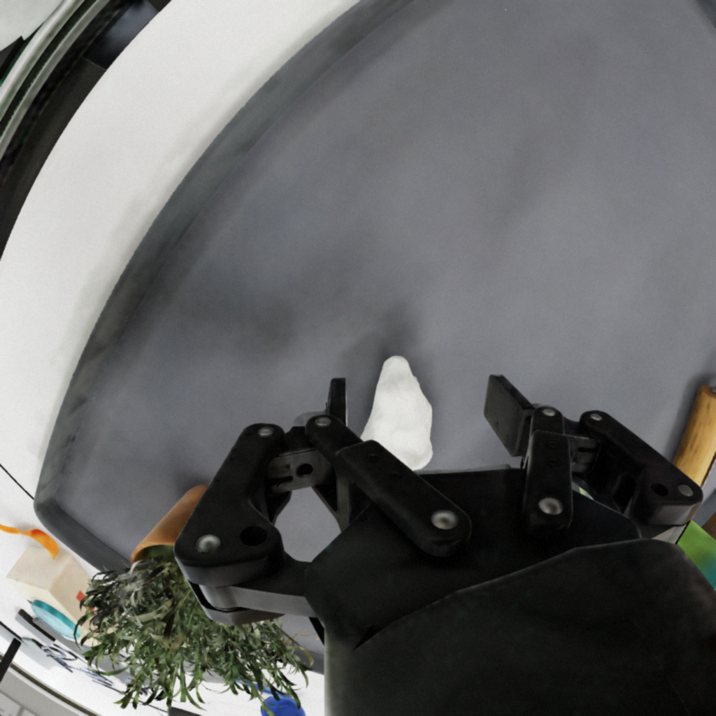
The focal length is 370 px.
the potted plant @ (161, 615) depth (mm) = 121
point (20, 280) depth from viewpoint (mm) = 181
depth to point (489, 202) (mm) = 180
measured depth of point (275, 696) (mm) = 149
point (650, 314) camera range (mm) = 206
point (489, 152) z-depth (mm) = 170
point (507, 113) depth estimate (mm) = 162
distance from camera to point (450, 87) (mm) = 157
